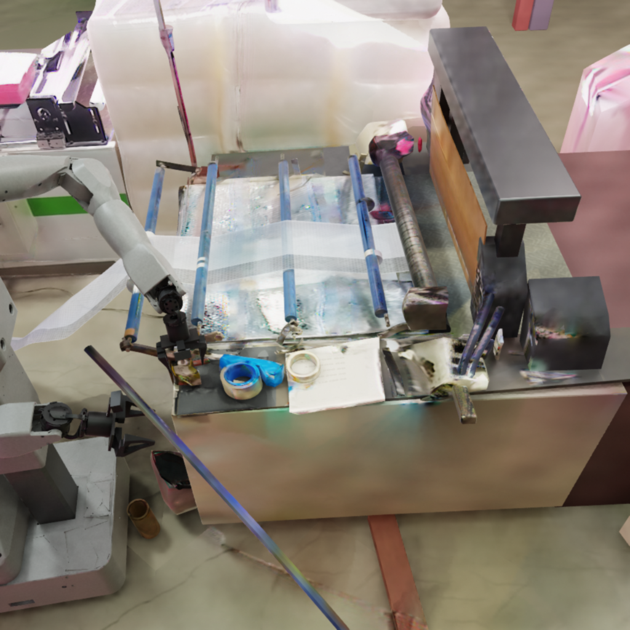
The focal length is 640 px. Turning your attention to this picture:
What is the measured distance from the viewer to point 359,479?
2.06 metres

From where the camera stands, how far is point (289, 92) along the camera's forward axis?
269.7cm

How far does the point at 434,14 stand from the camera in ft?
7.93

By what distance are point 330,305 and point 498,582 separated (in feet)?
3.62

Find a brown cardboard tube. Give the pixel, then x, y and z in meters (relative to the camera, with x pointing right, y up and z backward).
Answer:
[135, 513], at (-0.637, -0.705, -2.287)

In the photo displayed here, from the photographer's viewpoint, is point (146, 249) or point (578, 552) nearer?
point (146, 249)

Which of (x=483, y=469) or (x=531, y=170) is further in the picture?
(x=483, y=469)

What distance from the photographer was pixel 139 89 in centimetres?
267.1

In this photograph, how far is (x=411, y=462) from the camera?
1997 mm

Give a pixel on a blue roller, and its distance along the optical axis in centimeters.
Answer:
(198,316), 186.2 centimeters

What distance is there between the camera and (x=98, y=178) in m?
1.75

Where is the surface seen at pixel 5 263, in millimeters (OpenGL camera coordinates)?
(-1560, 262, -3243)

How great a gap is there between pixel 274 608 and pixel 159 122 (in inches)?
78.21

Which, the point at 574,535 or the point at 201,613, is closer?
the point at 201,613

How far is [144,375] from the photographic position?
2839 mm

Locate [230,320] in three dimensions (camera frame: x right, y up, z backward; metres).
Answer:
(-0.259, -0.016, -1.975)

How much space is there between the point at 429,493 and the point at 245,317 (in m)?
0.86

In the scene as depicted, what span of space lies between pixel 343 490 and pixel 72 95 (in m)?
1.94

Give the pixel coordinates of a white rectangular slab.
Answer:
(346, 387)

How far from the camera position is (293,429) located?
5.989 feet

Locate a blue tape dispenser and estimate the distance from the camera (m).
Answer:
(267, 373), 1.769 m
